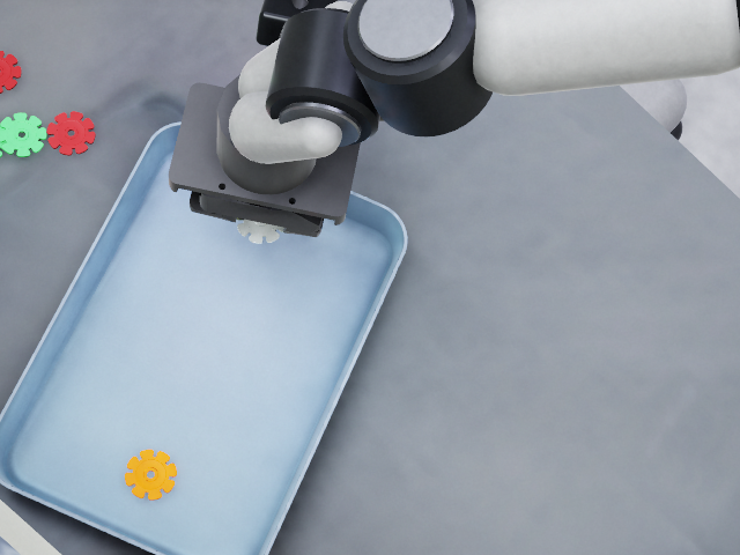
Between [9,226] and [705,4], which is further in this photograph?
[9,226]

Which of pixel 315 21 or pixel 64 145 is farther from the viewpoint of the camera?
pixel 64 145

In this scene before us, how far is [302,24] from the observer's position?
752 millimetres

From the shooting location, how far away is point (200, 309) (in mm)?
993

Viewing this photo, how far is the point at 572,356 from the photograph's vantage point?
101.0 centimetres

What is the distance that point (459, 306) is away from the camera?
3.326 ft

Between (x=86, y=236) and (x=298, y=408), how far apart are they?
0.602 ft

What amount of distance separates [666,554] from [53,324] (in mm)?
417

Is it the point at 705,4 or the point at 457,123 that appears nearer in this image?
the point at 705,4

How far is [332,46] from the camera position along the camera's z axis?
0.742 metres

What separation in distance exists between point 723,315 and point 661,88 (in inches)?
28.35

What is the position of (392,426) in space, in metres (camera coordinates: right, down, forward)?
(0.015, 0.097, 0.982)

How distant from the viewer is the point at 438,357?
1000 millimetres

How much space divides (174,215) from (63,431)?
16.3cm

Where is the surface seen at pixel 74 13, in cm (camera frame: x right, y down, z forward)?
(-20.7, -18.5, 106.0)

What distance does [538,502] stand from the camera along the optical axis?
38.34 inches

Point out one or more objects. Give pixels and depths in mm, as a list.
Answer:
- green snowflake block (12,127): 1022 mm
- orange snowflake block (161,476): 951 mm
- red snowflake block (79,141): 1025 mm

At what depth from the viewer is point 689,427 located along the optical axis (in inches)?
39.41
